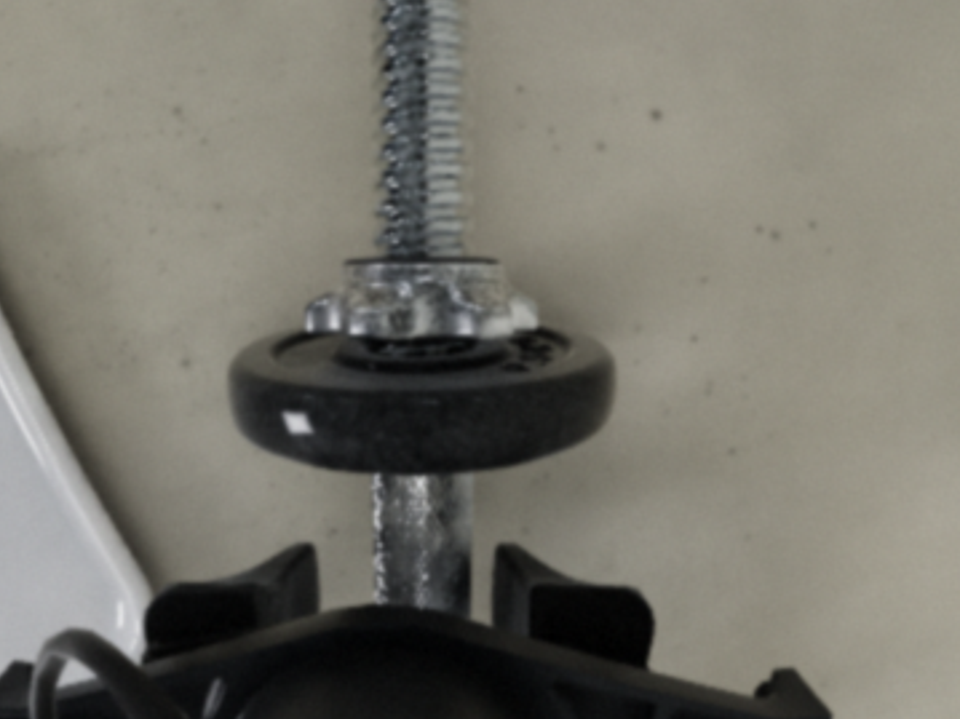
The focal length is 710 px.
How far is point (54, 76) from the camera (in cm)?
18.9
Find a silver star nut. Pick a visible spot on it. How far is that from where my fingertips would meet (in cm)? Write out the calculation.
Where the fingertips would meet: at (405, 582), depth ~ 20.3 cm
Silver star nut: at (356, 303), depth ~ 14.5 cm
Ahead = object depth - fingertip depth = 14.5 - 20.3 = -5.8 cm
Right of the fingertips ~ -0.8 cm
Down from the fingertips ~ -6.8 cm
Distance = sqrt(ahead**2 + right**2 + down**2) = sqrt((-5.8)**2 + (-0.8)**2 + (-6.8)**2) = 9.0 cm
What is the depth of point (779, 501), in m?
0.230
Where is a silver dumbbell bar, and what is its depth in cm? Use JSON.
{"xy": [413, 116], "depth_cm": 14.4}
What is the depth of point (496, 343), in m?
0.165
